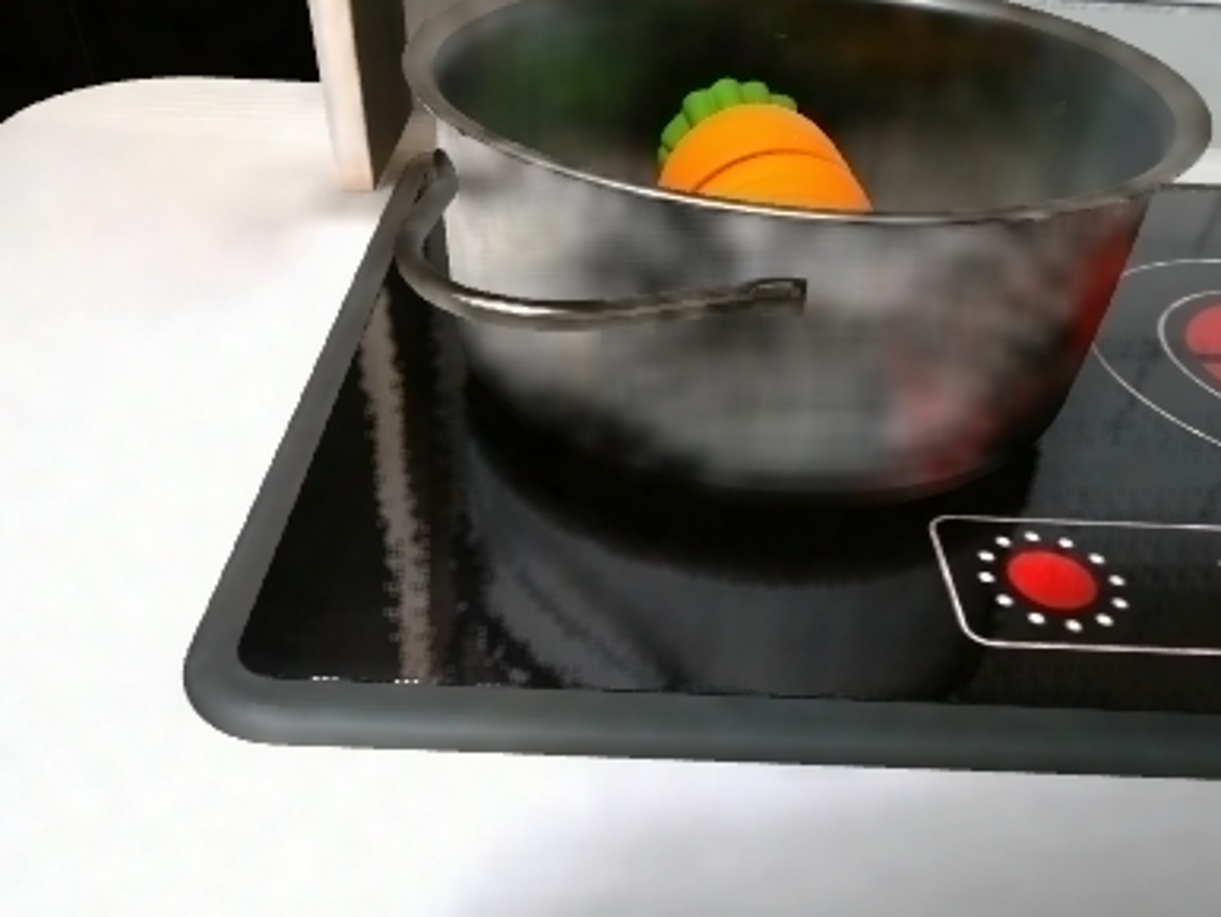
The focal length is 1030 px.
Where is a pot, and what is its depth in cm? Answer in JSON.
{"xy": [985, 191], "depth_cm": 20.6}
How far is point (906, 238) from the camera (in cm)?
12.3
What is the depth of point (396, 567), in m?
0.15
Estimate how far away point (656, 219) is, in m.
0.13
